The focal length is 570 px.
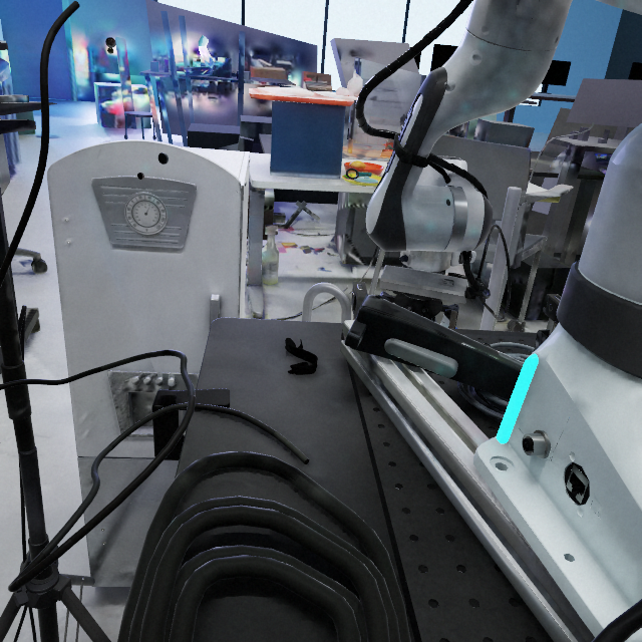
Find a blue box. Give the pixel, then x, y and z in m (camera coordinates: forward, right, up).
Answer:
(308, 150), at (2.148, -0.047, 0.639)

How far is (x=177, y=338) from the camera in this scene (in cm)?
87.1

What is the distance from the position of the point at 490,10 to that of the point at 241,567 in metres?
0.616

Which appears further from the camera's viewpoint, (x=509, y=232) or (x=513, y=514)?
(x=509, y=232)

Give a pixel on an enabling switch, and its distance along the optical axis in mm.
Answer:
[486,365], 497 mm

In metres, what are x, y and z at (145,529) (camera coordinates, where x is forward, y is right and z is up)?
(1.027, -0.314, -0.374)

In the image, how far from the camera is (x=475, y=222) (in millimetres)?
812

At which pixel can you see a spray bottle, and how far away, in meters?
[271, 272], 2.682 meters

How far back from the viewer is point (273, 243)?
104.25 inches

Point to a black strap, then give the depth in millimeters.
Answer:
(292,348), 622 millimeters

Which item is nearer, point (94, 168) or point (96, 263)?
point (94, 168)

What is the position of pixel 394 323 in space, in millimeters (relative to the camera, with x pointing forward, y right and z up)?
(500, 64, -2)

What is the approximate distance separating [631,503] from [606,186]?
174 millimetres

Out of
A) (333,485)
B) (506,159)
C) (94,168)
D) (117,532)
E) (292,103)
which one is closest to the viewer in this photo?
(333,485)

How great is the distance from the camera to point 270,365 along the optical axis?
1.984ft

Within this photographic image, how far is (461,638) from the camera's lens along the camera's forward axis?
325mm

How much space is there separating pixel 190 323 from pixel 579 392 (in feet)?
2.085

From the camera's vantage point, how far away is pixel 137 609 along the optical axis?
12.52 inches

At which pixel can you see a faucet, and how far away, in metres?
(312, 291), 1.087 metres

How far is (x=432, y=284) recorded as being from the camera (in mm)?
889

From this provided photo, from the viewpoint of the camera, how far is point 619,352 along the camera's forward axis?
0.312m

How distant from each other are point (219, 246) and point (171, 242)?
0.219ft
